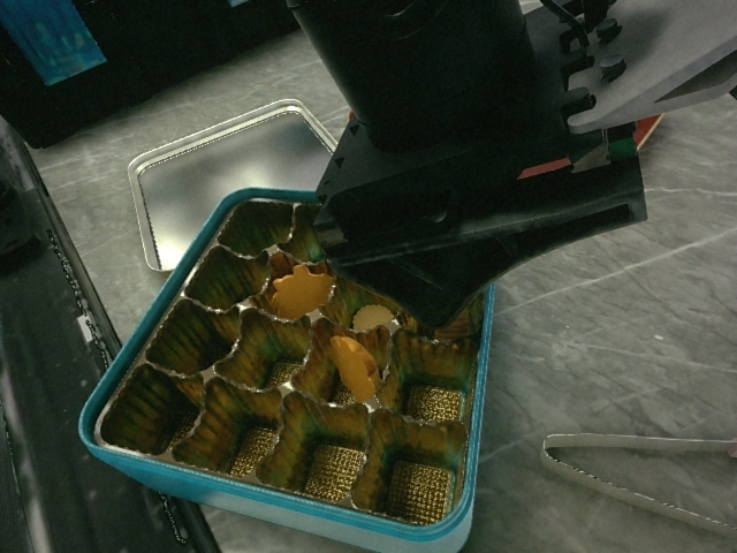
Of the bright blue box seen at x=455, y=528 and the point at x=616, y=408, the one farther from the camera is the point at x=616, y=408.
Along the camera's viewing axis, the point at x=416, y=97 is 119 millimeters out.
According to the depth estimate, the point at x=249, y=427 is 255 millimeters from the camera.
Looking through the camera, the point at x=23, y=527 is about 241 millimeters away.
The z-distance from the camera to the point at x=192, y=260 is 283 millimeters.
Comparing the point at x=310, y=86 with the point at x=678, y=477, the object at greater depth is the point at x=310, y=86.
